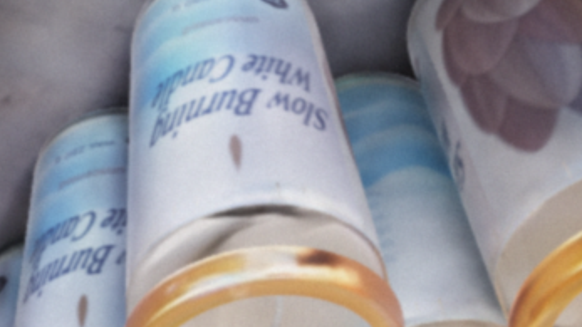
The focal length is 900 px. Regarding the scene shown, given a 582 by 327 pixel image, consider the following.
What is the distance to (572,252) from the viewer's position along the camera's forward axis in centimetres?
20.5

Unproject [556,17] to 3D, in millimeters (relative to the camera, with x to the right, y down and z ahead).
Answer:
(77, -43, 265)

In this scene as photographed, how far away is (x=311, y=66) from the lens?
26.8 cm

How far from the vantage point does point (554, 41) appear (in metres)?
0.26

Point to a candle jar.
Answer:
[279, 223]

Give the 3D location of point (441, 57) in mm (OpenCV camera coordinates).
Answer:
(48, -33, 286)

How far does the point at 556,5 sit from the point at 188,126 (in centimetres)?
11.7

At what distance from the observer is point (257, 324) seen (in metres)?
0.24

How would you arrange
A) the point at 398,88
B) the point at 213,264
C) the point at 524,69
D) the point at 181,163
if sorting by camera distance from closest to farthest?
the point at 213,264 → the point at 181,163 → the point at 524,69 → the point at 398,88

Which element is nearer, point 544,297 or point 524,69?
point 544,297

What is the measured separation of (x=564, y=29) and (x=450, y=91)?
0.04 metres

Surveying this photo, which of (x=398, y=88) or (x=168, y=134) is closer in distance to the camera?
(x=168, y=134)

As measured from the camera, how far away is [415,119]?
31.5cm

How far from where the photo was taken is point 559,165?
223 millimetres

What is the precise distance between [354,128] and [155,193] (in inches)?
4.07

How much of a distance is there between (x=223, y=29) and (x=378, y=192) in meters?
0.07

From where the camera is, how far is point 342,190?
226mm

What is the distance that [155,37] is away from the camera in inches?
11.01
